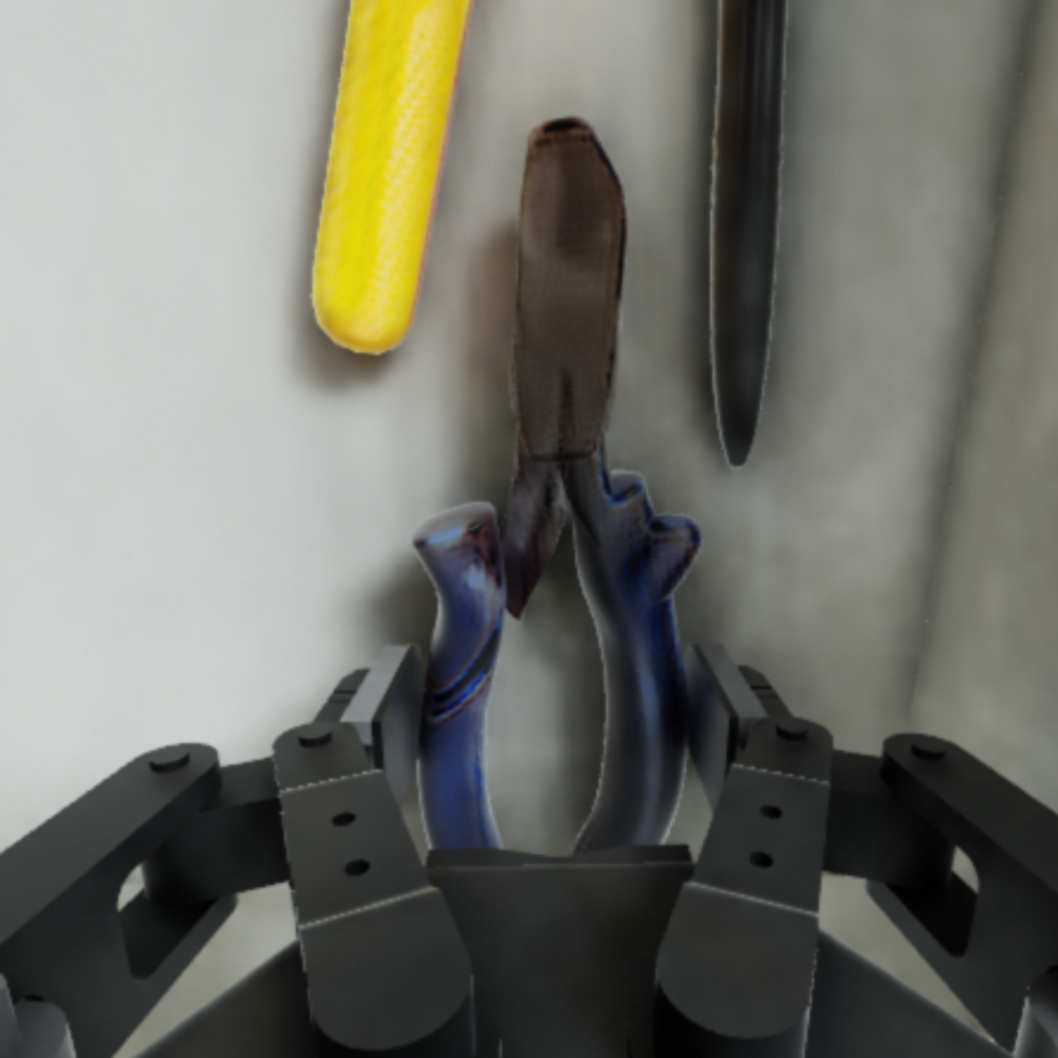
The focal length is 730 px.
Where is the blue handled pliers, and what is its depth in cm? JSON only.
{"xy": [621, 590], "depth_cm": 13.5}
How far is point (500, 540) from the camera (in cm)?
13.6
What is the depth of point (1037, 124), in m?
0.135
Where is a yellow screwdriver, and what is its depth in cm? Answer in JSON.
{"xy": [365, 315], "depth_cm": 13.1}
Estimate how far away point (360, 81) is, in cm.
12.1
